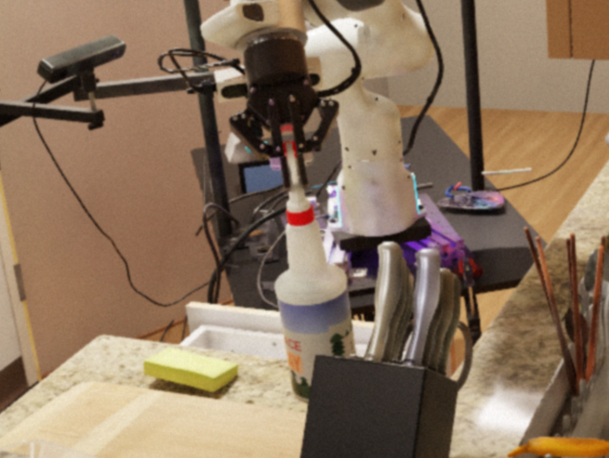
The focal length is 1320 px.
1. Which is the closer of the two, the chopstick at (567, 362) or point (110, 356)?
The chopstick at (567, 362).
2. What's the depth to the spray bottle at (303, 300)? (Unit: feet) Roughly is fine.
5 feet.
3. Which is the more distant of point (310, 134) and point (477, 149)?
Point (310, 134).
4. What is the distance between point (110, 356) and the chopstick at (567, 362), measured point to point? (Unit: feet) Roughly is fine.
2 feet.
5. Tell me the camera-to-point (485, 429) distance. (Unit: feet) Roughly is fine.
5 feet.
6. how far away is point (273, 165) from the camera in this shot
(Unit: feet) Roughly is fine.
5 feet.
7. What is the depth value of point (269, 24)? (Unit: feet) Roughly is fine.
5 feet.
